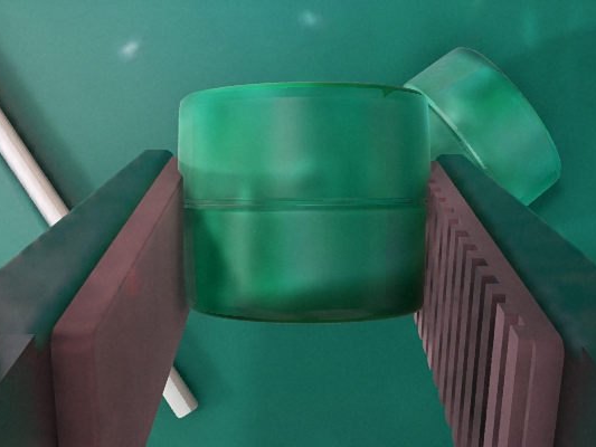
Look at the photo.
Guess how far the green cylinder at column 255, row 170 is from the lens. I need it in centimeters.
about 9.1 cm

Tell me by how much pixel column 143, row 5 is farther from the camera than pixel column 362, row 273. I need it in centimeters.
about 7.9 cm

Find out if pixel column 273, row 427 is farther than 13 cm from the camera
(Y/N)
Y

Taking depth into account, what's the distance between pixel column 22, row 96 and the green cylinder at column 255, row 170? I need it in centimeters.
about 9.9 cm

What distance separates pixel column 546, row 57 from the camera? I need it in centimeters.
about 17.2 cm

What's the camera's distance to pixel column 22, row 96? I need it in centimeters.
about 17.1 cm

